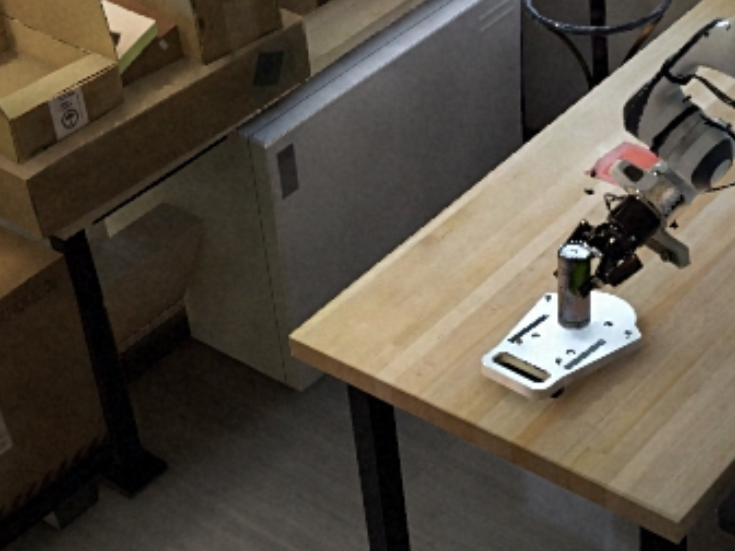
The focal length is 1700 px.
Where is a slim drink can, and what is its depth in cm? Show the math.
Position in the image: (567, 270)
Endpoints: (574, 242), (574, 329)
Size in pixels = 329 − 242 = 87 px
Real size ≈ 13.9 cm
Depth = focal length × real size ÷ size in pixels = 1700 × 13.9 ÷ 87 = 271.6 cm
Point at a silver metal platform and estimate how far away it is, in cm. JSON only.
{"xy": [547, 364], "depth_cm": 262.8}
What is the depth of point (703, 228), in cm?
293.7
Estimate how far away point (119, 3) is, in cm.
336.4
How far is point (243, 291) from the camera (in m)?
3.758
